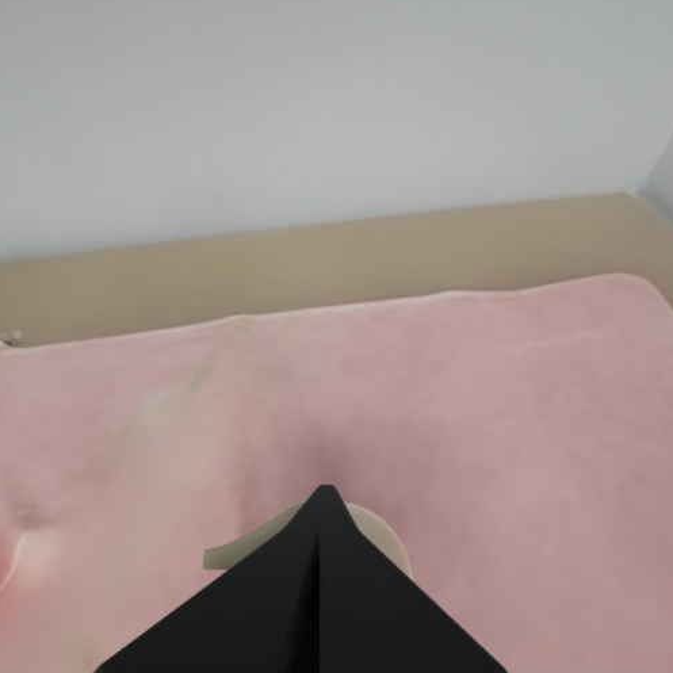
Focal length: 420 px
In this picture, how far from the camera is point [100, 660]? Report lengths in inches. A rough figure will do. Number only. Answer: 9
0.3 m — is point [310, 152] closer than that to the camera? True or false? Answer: false
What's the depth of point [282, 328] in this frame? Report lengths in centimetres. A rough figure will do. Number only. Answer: 41
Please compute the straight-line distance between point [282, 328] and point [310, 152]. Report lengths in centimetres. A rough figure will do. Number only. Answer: 21
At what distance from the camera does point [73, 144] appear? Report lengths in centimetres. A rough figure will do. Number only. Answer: 43
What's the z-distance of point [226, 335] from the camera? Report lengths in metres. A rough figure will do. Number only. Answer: 0.40
